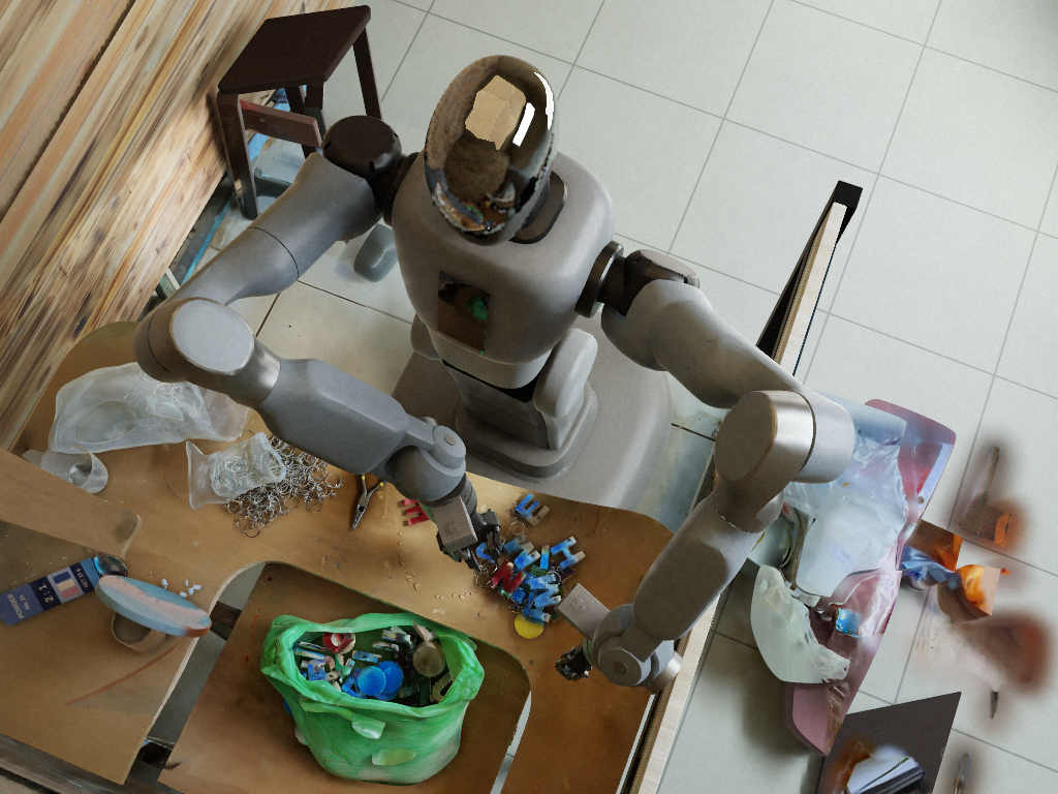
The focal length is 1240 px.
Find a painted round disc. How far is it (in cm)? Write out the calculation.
Location: (155, 599)
Endpoints: (97, 584), (209, 629)
Span in the image = √((209 - 97)² + (629 - 584)²) = 121 px
True span ≈ 17.0 cm
Distance from the camera = focal length × true span / span in the image = 1240 × 17.0 / 121 = 174.2 cm
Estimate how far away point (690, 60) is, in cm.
312.8
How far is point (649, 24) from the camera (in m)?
3.16
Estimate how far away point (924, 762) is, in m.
2.51
